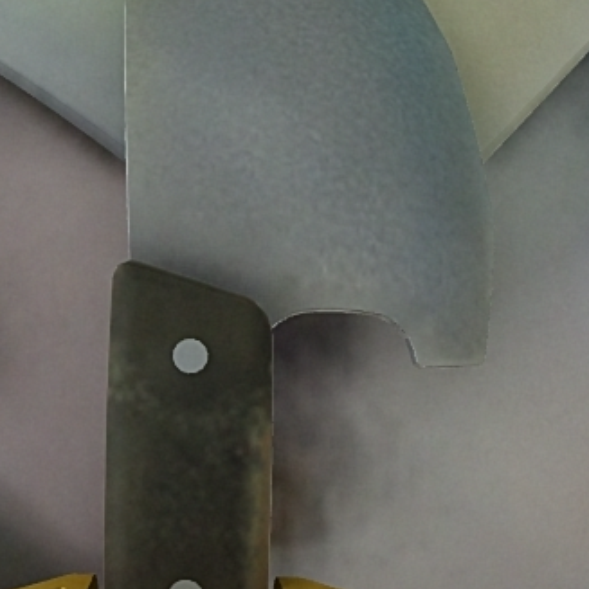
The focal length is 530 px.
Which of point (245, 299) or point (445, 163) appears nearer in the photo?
point (245, 299)

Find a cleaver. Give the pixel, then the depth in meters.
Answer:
(301, 65), 0.121 meters

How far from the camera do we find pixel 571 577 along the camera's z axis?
16.7cm

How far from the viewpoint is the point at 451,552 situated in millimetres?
164

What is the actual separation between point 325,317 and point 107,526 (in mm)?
113

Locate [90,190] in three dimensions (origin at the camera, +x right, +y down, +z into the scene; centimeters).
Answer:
(-6.9, -3.9, 17.5)

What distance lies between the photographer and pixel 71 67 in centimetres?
16.1

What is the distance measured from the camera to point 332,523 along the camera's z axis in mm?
161

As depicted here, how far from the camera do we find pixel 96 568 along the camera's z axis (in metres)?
0.149

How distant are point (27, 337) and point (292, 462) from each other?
0.099 meters

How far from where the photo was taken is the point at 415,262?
11.0 centimetres

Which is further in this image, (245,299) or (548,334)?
(548,334)

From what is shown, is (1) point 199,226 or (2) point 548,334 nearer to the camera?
(1) point 199,226

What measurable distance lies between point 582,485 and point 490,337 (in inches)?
2.68

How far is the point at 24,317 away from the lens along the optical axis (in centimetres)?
16.4

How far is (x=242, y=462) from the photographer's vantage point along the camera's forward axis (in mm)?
78

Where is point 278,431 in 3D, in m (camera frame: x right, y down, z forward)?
(-0.005, 0.044, 0.165)

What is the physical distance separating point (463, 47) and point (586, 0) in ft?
0.289
